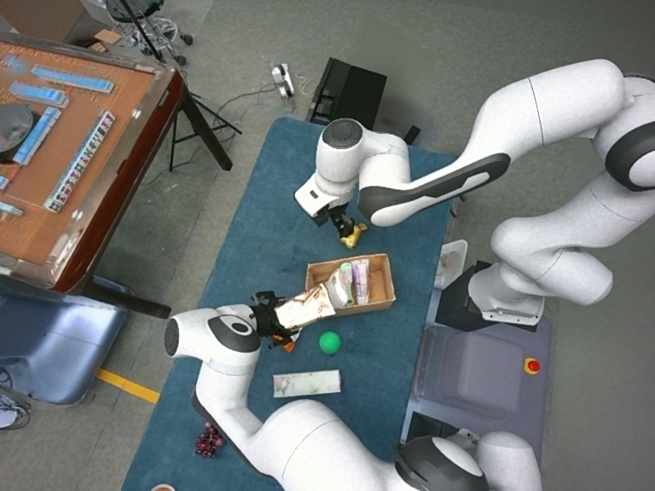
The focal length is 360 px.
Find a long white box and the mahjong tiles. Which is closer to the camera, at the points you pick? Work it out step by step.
Long white box: at (330, 379), depth ≈ 101.8 cm
Mahjong tiles: at (84, 161), depth ≈ 134.1 cm
Depths: 101.8 < 134.1
Closer to the camera: long white box
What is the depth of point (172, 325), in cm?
64.2
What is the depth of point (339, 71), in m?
2.38
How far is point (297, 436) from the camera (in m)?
0.45
